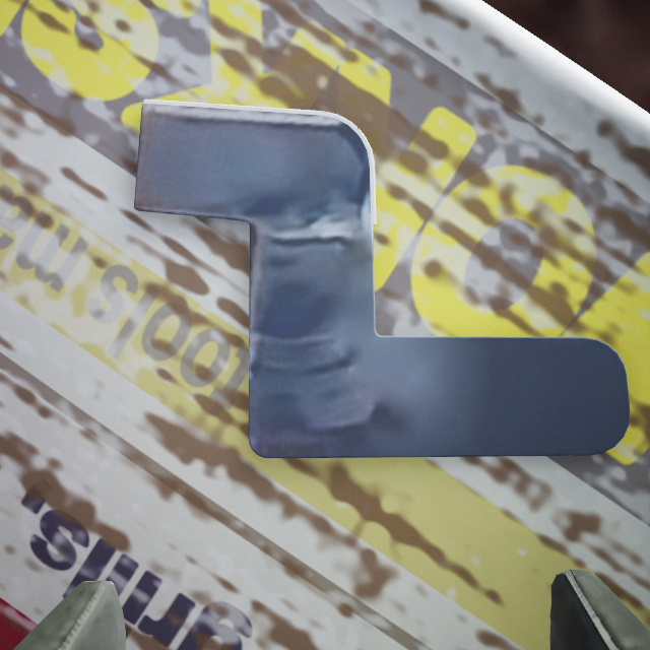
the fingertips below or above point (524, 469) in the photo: Below.
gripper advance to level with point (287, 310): 10.2 centimetres.
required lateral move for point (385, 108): Right.
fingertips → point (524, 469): 10.8 centimetres.
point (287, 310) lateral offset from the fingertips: Left by 1.3 centimetres.
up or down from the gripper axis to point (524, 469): Down.
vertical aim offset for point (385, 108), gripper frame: Up by 4.4 centimetres.
